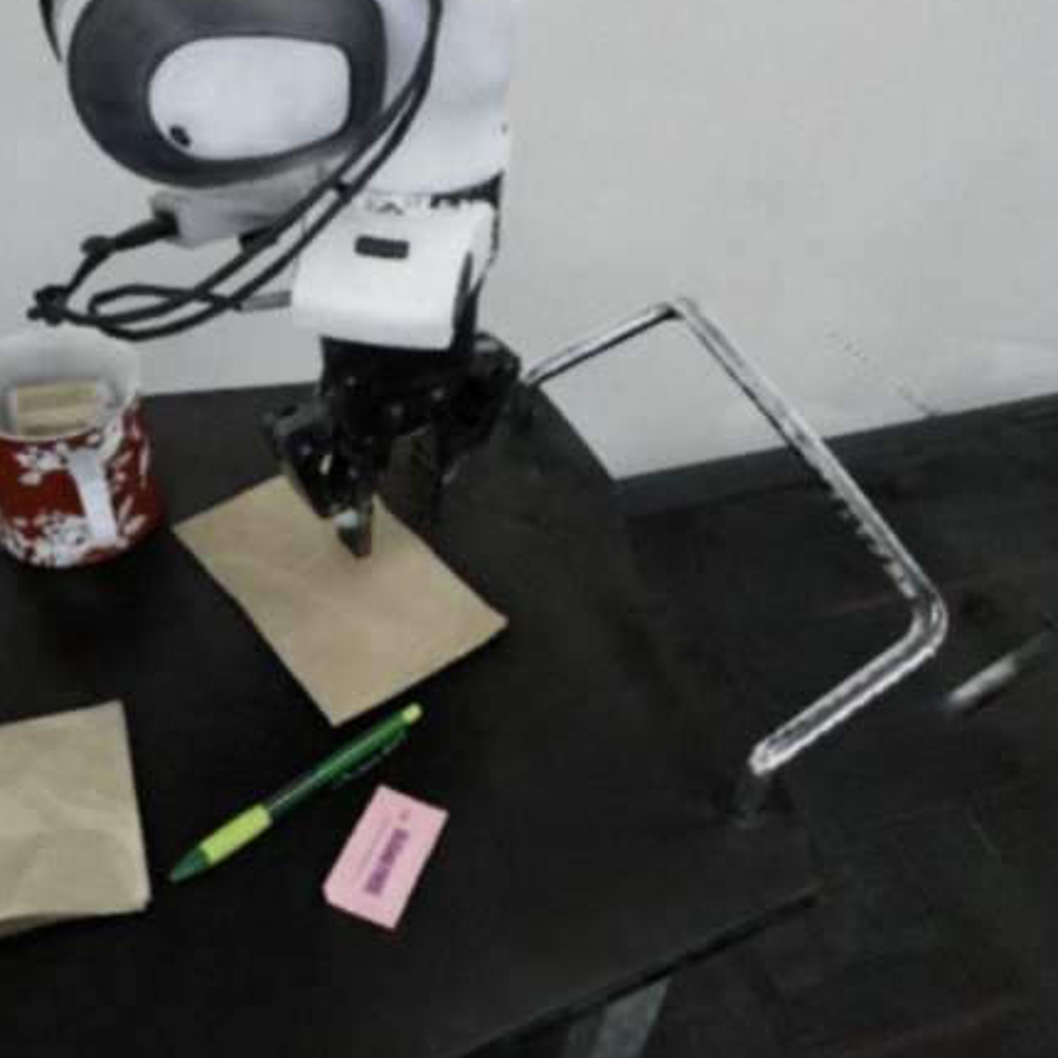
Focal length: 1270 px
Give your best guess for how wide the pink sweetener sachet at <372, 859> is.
1.4 inches
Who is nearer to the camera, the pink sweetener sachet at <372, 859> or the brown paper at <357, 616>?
the pink sweetener sachet
